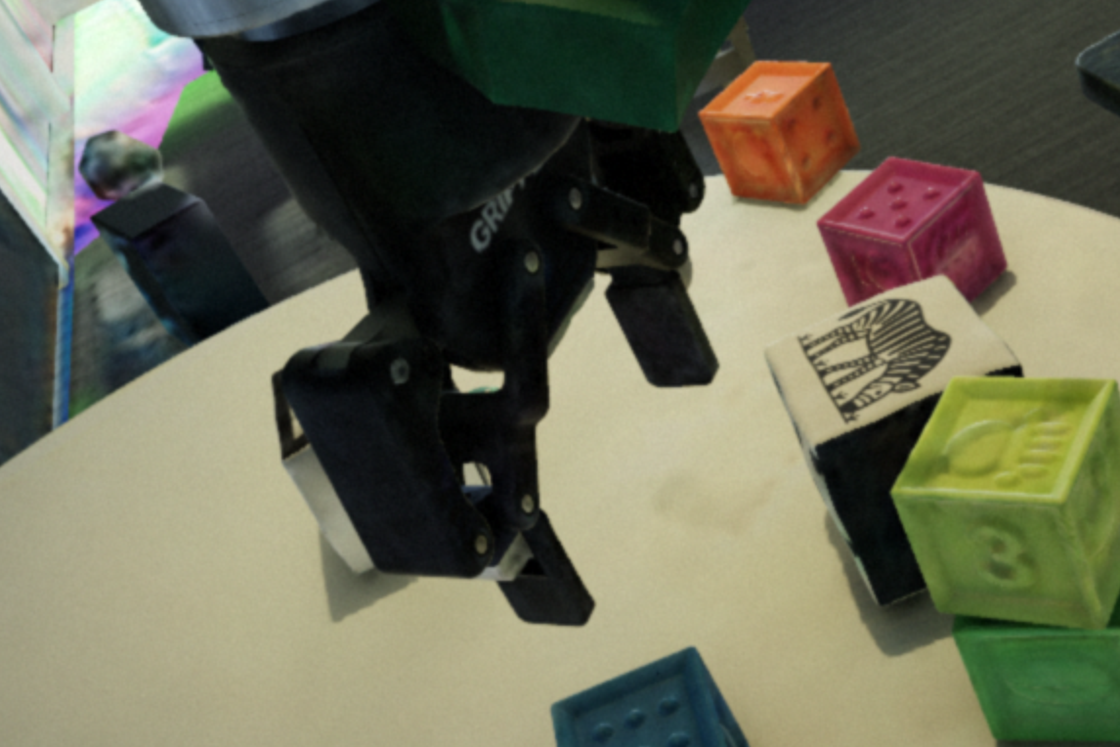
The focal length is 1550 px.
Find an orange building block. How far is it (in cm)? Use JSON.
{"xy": [782, 116], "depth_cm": 81.4}
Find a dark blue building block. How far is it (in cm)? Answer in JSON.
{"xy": [655, 726], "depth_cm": 51.2}
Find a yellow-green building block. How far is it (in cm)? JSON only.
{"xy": [984, 497], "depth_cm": 44.8}
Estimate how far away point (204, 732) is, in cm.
68.7
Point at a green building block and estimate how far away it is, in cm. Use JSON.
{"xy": [1095, 697], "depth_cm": 49.1}
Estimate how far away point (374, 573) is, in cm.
72.8
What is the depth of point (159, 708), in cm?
71.3
